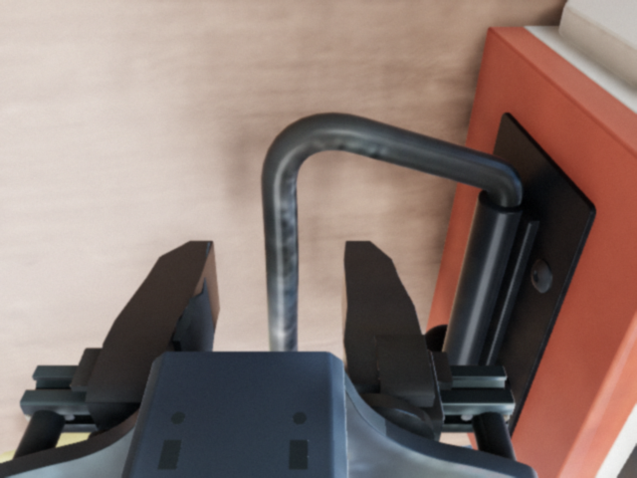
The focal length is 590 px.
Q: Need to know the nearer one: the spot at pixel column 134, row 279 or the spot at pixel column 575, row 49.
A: the spot at pixel column 575, row 49
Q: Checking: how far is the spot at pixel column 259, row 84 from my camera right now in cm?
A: about 15.9 centimeters
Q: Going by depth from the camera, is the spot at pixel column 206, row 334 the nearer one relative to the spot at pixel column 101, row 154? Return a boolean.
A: true
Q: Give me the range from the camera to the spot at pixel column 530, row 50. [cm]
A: about 14.3 centimeters
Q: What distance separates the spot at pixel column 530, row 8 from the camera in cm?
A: about 15.6 centimeters
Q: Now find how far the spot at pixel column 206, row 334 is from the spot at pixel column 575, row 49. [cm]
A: about 11.4 centimeters
